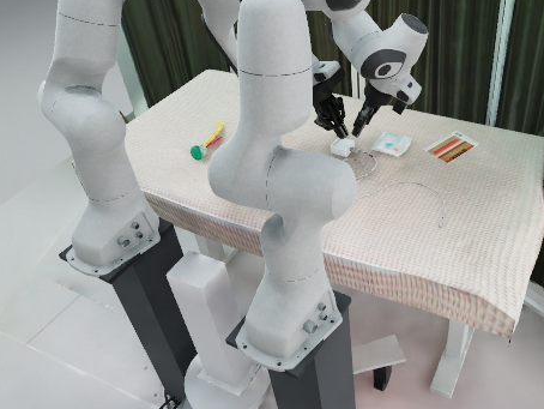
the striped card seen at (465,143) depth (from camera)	1.5 meters
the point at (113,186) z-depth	1.2 meters
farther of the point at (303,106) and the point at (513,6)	The point at (513,6)
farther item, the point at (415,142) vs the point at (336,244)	The point at (415,142)
